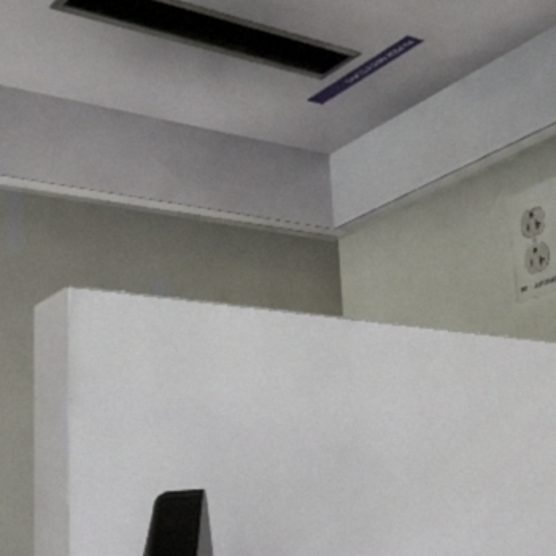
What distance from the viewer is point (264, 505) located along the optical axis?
0.816 ft

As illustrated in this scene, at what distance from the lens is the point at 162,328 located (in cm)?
24.6

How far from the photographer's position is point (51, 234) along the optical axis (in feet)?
4.105

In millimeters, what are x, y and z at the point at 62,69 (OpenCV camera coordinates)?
(-222, -215, 1201)

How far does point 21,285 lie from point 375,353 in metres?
0.984

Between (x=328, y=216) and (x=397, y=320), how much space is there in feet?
0.558

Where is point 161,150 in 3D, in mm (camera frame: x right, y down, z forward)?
(-133, -146, 1322)

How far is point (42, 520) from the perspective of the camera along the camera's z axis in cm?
23.5

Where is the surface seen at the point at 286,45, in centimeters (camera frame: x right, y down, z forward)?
(1.0, -24.5, 122.1)

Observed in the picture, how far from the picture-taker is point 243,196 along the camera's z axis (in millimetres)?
1371

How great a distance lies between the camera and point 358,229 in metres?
1.436

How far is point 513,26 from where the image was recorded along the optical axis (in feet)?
3.785

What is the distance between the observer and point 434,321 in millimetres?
1299

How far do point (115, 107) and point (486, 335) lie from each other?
1045 millimetres

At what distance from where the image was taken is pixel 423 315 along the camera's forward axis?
51.85 inches
